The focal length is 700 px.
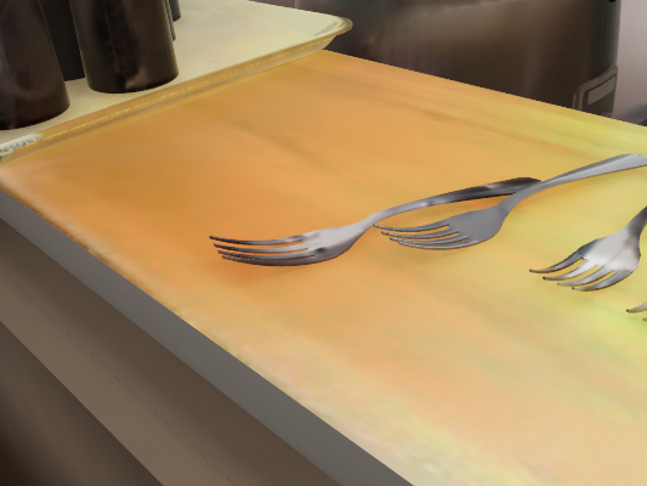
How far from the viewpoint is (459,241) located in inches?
12.84

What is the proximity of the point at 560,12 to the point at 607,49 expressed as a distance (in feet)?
0.34

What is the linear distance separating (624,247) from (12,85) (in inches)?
15.19

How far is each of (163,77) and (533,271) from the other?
356 millimetres

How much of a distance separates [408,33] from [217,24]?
0.19 metres

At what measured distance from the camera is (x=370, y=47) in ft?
2.40

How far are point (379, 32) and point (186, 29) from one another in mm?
195

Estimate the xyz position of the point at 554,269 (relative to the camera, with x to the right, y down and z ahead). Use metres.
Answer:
(0.097, 0.011, 0.290)

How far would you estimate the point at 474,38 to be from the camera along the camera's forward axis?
0.69 metres

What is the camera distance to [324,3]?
2.489 ft

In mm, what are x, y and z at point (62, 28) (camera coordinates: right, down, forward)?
(-200, -165, 540)

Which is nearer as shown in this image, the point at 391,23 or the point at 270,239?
the point at 270,239

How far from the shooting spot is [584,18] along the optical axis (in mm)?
716

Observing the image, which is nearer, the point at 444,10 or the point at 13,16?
the point at 13,16

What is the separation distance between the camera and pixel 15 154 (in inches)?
17.29

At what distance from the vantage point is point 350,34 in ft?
2.44

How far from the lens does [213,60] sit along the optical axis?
588 mm

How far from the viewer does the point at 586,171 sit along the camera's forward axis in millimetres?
364

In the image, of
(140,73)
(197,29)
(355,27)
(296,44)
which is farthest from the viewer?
(355,27)

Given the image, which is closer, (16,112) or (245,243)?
(245,243)

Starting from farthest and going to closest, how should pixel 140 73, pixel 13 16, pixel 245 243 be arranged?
pixel 140 73
pixel 13 16
pixel 245 243

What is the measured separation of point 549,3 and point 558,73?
75mm

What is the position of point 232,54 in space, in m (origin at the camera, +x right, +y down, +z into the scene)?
(-0.078, -0.162, 0.600)
